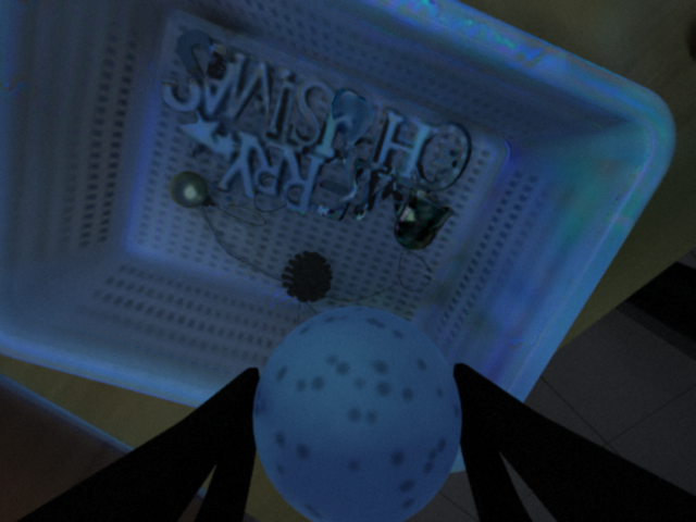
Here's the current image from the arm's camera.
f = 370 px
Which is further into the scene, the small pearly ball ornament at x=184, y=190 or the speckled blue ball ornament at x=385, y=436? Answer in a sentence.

Of the small pearly ball ornament at x=184, y=190 and the speckled blue ball ornament at x=385, y=436, the one with the larger depth is the small pearly ball ornament.

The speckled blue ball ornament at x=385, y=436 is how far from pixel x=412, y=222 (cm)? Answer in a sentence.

From pixel x=412, y=222 to the speckled blue ball ornament at x=385, y=436 it is 20.7 centimeters.

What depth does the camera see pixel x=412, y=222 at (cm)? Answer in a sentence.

Seen from the camera, pixel x=412, y=222 lies at a depth of 27.3 centimeters.

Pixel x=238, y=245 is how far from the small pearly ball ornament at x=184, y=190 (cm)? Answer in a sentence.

The real-world distance between the small pearly ball ornament at x=184, y=190 and pixel x=238, y=245 is approximately 6.3 centimeters.

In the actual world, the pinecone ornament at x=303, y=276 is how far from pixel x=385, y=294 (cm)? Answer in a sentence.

Pixel x=385, y=294 lies at a distance from the pinecone ornament at x=303, y=276 of about 8.1 centimeters.

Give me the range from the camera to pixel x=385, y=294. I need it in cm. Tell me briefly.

The depth of pixel x=385, y=294 is 33.2 centimeters.

